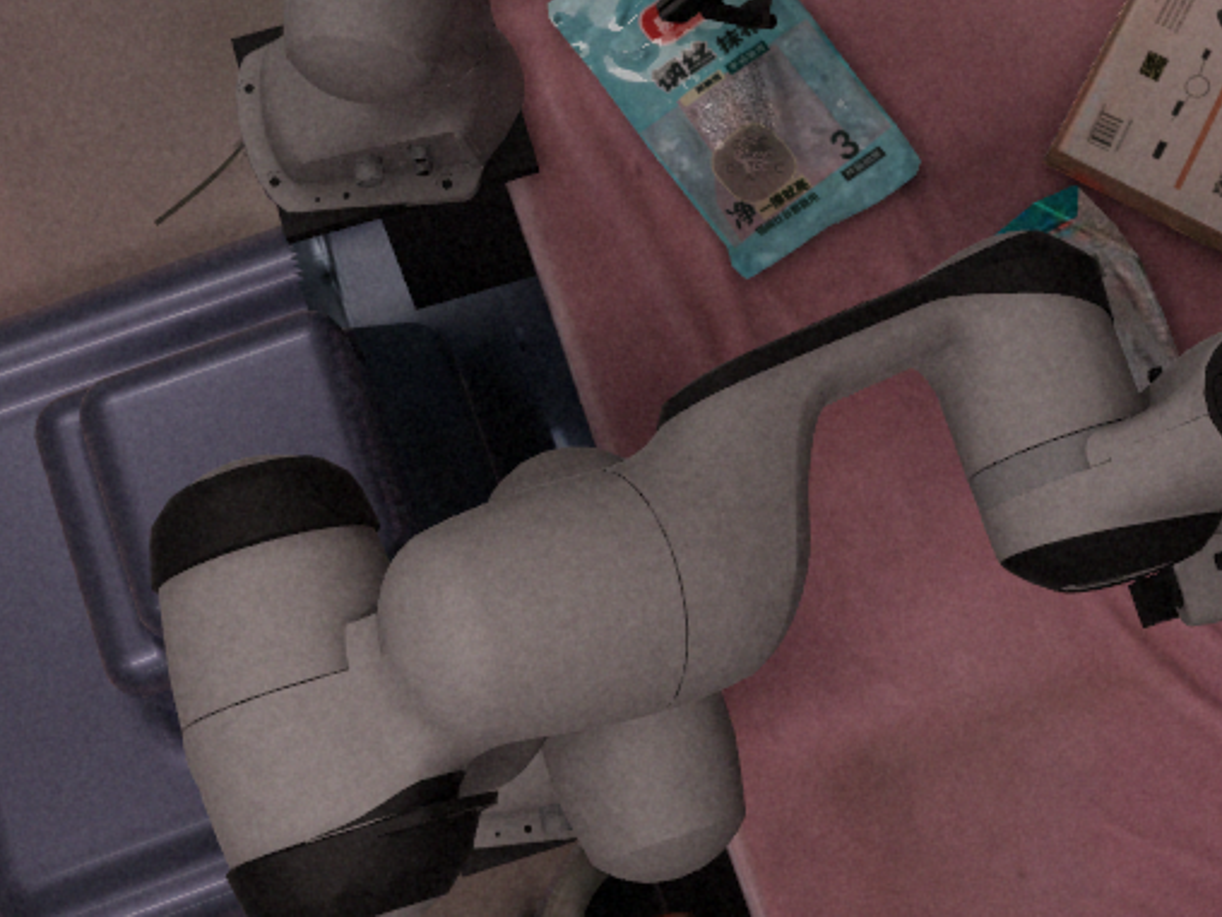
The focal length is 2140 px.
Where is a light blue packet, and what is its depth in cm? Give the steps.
Location: (795, 145)
Opposite edges: (650, 149), (817, 25)
Apparent size = √((817 − 650)² + (149 − 25)²) = 208 px
Actual size ≈ 16.7 cm
Depth = focal length × actual size ÷ apparent size = 2140 × 16.7 ÷ 208 = 171.8 cm
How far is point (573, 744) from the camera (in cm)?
120.2
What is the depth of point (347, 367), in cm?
162.9
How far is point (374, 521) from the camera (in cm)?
96.4
